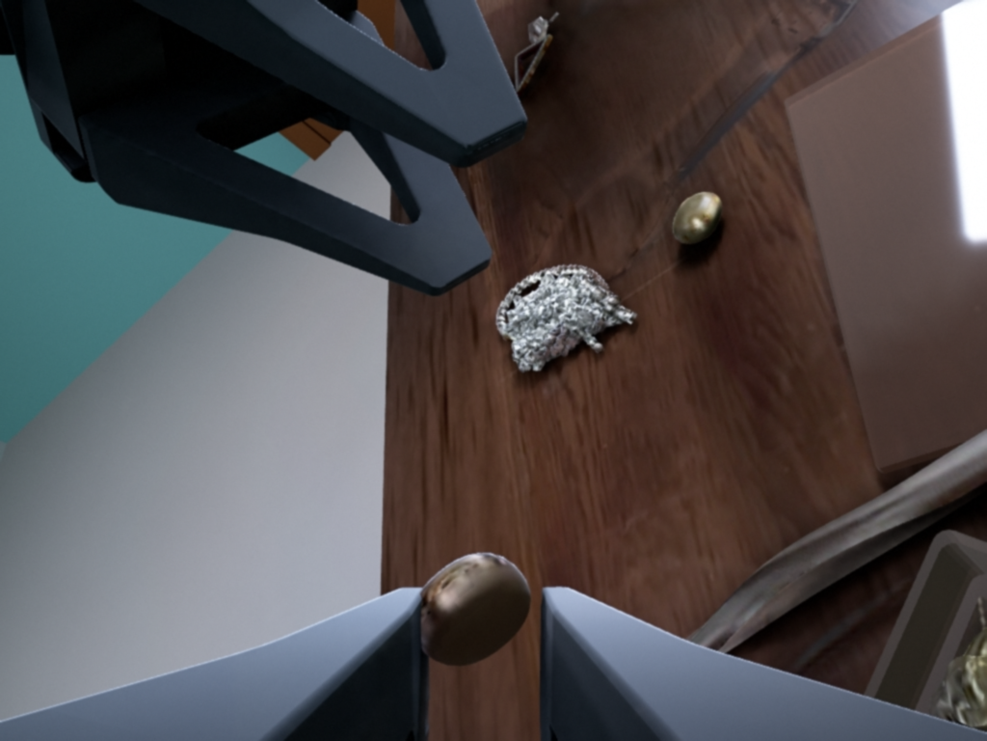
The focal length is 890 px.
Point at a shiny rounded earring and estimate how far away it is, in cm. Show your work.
Location: (468, 587)
Edge pixels: (426, 653), (514, 565)
Size in pixels = √((514 − 426)² + (653 − 565)²) = 124 px
Physical size ≈ 1.1 cm
Distance from the camera = focal length × physical size / size in pixels = 890 × 1.1 / 124 = 7.9 cm
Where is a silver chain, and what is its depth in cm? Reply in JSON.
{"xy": [573, 316], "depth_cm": 24.2}
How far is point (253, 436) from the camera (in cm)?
200.2
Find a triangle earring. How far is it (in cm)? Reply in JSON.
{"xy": [542, 43], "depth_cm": 32.4}
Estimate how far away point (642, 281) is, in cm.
23.8
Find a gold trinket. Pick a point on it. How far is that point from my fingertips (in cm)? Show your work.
Where the fingertips would meet: pixel (484, 650), depth ≈ 8.8 cm
Gold trinket: pixel (698, 207), depth ≈ 22.5 cm
Forward = object depth − fingertip depth = 22.5 − 8.8 = 13.7 cm
Right of the fingertips ≈ 5.2 cm
Down from the fingertips ≈ -6.8 cm
Distance = √(forward² + right² + down²) = √(13.7² + 5.2² + (-6.8)²) = 16.2 cm
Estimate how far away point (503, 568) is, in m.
0.080
